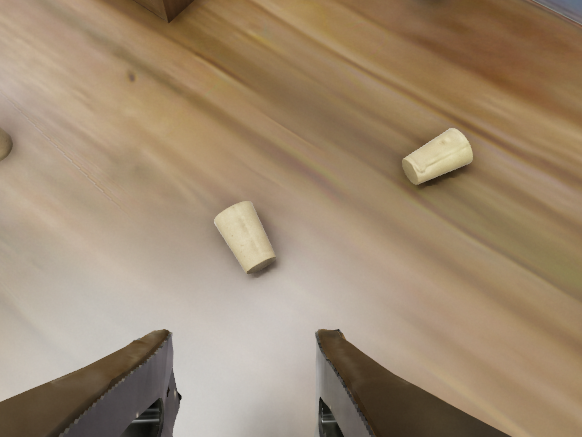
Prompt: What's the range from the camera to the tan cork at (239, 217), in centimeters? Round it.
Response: The depth is 25 centimeters.

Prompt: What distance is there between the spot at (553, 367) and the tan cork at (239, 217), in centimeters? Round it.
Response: Roughly 16 centimeters in a straight line.

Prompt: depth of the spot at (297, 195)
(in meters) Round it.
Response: It's 0.28 meters away.

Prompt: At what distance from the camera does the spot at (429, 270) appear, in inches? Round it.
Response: The depth is 10 inches.

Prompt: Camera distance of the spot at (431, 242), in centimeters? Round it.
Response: About 27 centimeters from the camera.

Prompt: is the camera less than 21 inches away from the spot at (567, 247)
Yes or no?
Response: yes

